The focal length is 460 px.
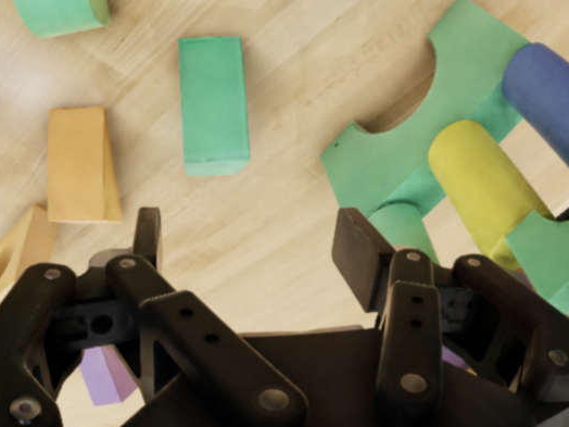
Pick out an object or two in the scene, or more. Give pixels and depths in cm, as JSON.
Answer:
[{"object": "yellow cylinder block", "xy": [476, 168], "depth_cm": 20.6}]

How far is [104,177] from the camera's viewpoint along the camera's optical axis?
264 millimetres

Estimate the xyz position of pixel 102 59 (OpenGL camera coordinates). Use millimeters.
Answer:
(-106, 90, -241)

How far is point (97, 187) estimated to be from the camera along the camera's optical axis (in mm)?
261

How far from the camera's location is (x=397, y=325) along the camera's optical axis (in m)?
0.09

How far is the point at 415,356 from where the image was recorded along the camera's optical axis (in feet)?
0.27

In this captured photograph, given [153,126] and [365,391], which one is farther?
[153,126]

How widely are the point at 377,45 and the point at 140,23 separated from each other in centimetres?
14.8

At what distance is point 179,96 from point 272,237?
0.15 m

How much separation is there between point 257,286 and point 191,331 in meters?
0.34

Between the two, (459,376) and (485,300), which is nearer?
(459,376)

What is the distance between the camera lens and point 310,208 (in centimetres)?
36.3

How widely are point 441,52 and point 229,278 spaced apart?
260mm

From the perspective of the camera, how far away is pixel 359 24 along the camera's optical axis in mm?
262

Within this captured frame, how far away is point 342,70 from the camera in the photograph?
0.925 ft

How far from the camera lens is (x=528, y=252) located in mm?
169

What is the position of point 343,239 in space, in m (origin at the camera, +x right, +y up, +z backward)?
(0.021, -0.009, -0.162)
